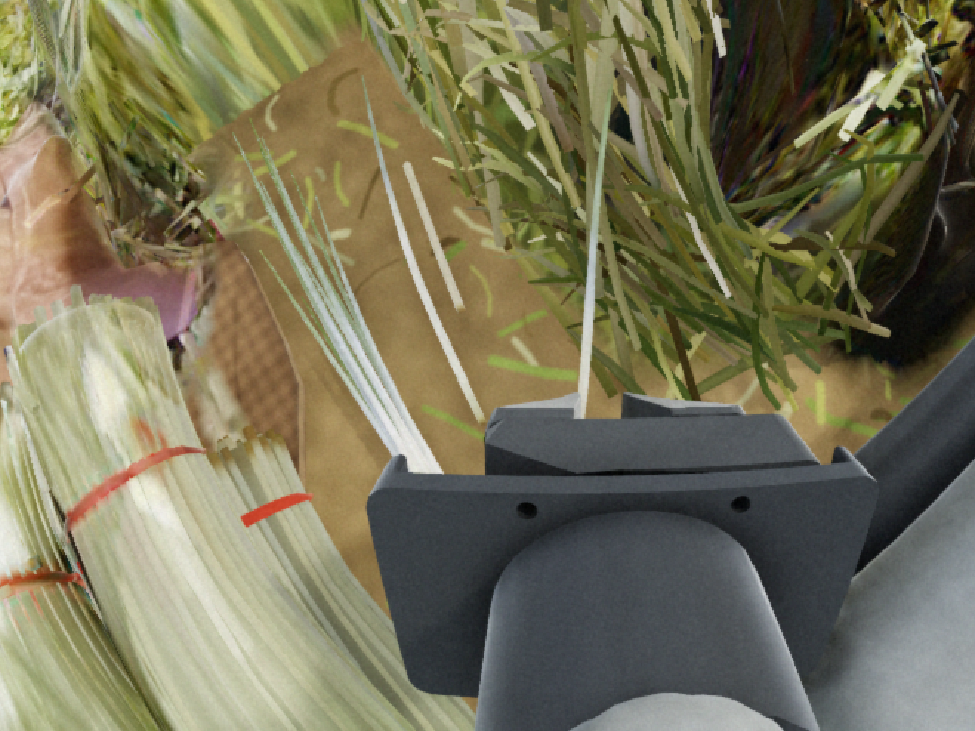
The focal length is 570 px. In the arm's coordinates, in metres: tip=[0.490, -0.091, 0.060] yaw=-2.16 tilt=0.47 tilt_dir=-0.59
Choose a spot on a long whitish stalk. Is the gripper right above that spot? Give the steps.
Long whitish stalk: pixel (589, 286)
Going straight down, the gripper lands at: (588, 413)
Gap right in the image ≈ -0.002 m
Gap up in the image ≈ 0.050 m
Image right, in the arm's axes = (cos(yaw), sin(yaw)) = (cos(-2.16), sin(-2.16)) = (-0.556, -0.831)
Image up, in the arm's axes = (-sin(yaw), cos(yaw)) = (0.831, -0.556)
Move = gap right × image right + gap up × image up = -0.002 × (-0.556, -0.831) + 0.050 × (0.831, -0.556) = (0.043, -0.026) m
New position = tip + move = (0.490, -0.091) + (0.043, -0.026) = (0.533, -0.117) m
Distance to move = √(0.043² + (-0.026)²) = 0.050 m
Lined up (within 0.02 m)? 0.050 ≥ 0.02, so no
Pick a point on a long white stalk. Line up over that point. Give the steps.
Long white stalk: pixel (422, 207)
Going straight down, the gripper lands at: (588, 413)
Gap right in the image ≈ -0.097 m
Gap up in the image ≈ 0.117 m
Image right, in the arm's axes = (cos(yaw), sin(yaw)) = (cos(-2.16), sin(-2.16)) = (-0.556, -0.831)
Image up, in the arm's axes = (-sin(yaw), cos(yaw)) = (0.831, -0.556)
Move = gap right × image right + gap up × image up = -0.097 × (-0.556, -0.831) + 0.117 × (0.831, -0.556) = (0.151, 0.016) m
New position = tip + move = (0.490, -0.091) + (0.151, 0.016) = (0.641, -0.075) m
Distance to move = √(0.151² + 0.016²) = 0.152 m
Lined up to begin with (within 0.02 m)? 0.152 ≥ 0.02, so no
